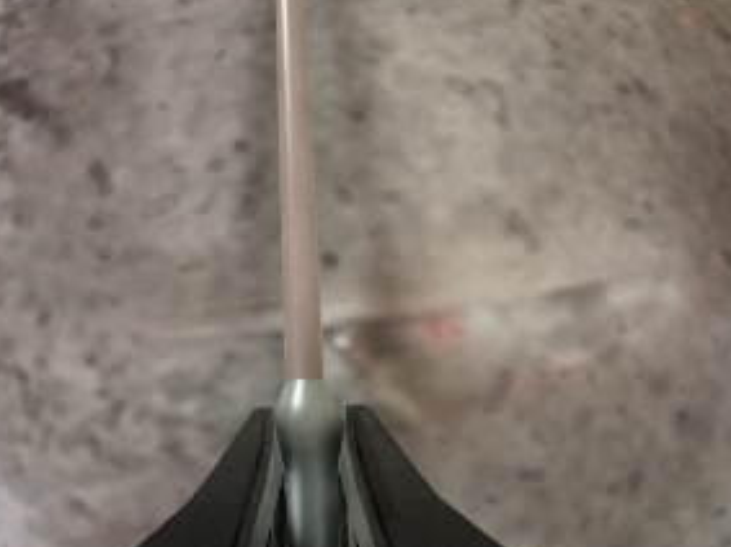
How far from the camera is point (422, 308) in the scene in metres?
0.124

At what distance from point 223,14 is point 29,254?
0.271ft

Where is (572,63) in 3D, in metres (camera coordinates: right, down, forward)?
(0.058, -0.057, 0.141)

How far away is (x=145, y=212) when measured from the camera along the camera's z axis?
12.6 cm

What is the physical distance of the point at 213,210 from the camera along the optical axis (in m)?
0.127

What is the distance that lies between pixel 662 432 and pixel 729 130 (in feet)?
0.291

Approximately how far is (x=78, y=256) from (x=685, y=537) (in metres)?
0.165

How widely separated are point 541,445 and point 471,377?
0.023 metres

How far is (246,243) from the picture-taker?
126 mm

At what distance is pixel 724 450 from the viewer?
12.0 cm

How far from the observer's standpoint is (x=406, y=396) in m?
0.120

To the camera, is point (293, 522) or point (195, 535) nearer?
point (195, 535)

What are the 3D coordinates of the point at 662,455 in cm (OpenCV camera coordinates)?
(7.2, 4.4, 11.9)

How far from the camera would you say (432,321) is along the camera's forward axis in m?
0.124

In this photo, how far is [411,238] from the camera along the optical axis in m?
0.128

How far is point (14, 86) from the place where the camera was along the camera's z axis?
0.435 ft

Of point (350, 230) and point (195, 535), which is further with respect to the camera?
point (350, 230)

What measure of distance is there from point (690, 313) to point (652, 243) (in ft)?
0.067

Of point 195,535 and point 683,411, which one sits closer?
point 195,535

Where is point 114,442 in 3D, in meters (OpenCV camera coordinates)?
(-0.055, 0.039, 0.114)

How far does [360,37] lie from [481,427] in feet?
0.331

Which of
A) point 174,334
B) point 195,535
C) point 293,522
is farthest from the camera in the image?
point 174,334

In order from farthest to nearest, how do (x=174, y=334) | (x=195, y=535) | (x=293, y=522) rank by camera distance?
1. (x=174, y=334)
2. (x=293, y=522)
3. (x=195, y=535)
